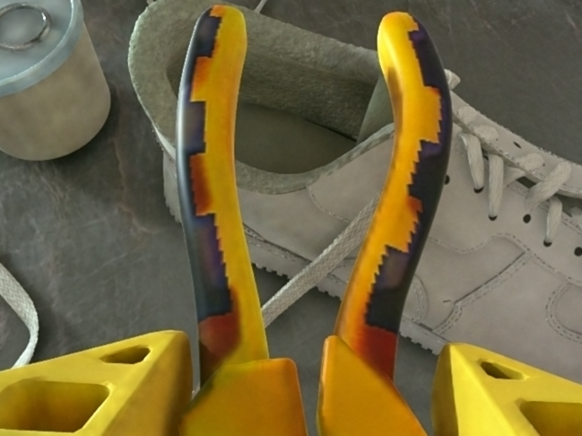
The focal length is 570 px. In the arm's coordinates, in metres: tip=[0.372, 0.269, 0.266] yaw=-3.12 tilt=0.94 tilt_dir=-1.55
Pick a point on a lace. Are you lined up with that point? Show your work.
Lace: at (332, 257)
Spot straight below the gripper: (308, 432)
Error right in the picture: about 0.005 m
Error up in the picture: about 0.055 m
Picture right, in the arm's axes = (cos(yaw), sin(yaw)) = (cos(-3.12), sin(-3.12)) = (-1.000, -0.022)
Picture up, in the arm's axes = (-sin(yaw), cos(yaw)) = (0.022, -1.000)
Move = error right * picture right + error up * picture up = 0.005 * (-1.000, -0.022) + 0.055 * (0.022, -1.000) = (-0.004, -0.055) m
New position = tip + move = (0.372, 0.269) + (-0.004, -0.055) = (0.368, 0.214) m
Length of the move = sqrt((-0.004)^2 + (-0.055)^2) = 0.055 m
Lined up (within 0.02 m)? 0.055 >= 0.02, so no
